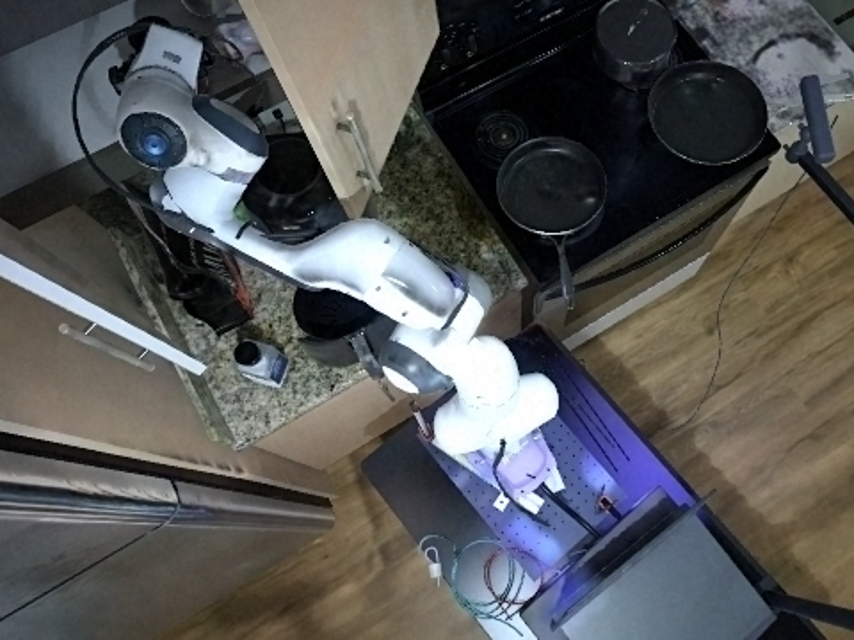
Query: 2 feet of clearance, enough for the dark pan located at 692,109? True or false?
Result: true
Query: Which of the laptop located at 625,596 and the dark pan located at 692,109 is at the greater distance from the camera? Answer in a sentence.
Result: In terms of distance to the camera, between the laptop located at 625,596 and the dark pan located at 692,109 the larger belongs to the dark pan.
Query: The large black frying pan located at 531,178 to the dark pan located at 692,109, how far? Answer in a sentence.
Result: The large black frying pan located at 531,178 and the dark pan located at 692,109 sit about 1.6 feet from each other.
